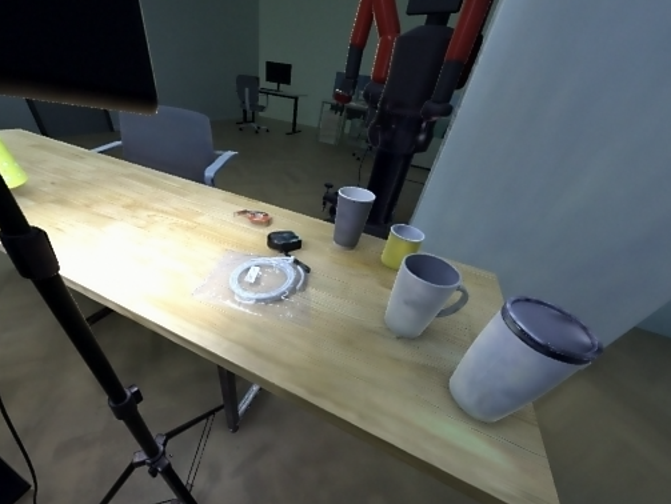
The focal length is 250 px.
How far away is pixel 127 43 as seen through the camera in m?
0.180

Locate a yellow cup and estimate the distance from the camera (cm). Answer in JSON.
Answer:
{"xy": [406, 240], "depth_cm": 57.1}

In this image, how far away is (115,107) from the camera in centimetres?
18.5

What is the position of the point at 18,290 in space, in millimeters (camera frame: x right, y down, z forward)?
(-1656, 202, 1084)

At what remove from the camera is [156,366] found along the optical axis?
0.939 metres

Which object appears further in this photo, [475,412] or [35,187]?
[35,187]

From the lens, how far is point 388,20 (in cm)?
168.1

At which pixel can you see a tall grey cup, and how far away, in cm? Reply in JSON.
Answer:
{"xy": [350, 210], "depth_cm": 58.5}

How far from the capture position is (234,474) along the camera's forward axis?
2.351ft

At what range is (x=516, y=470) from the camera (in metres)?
0.305

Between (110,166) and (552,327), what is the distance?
125.3 cm

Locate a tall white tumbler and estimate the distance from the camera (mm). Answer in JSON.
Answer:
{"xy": [504, 352], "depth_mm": 294}

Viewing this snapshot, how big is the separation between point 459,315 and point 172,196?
82.5cm

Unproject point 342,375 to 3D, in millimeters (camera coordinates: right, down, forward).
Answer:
(4, 183, 356)

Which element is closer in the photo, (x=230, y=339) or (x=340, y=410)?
(x=340, y=410)

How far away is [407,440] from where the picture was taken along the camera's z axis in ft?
0.992

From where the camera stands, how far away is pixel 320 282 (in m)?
0.525

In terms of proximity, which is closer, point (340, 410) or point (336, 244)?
point (340, 410)

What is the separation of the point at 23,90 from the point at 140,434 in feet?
1.542

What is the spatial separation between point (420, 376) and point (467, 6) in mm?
1697

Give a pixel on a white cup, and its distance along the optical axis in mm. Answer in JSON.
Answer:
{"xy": [427, 276], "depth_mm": 453}
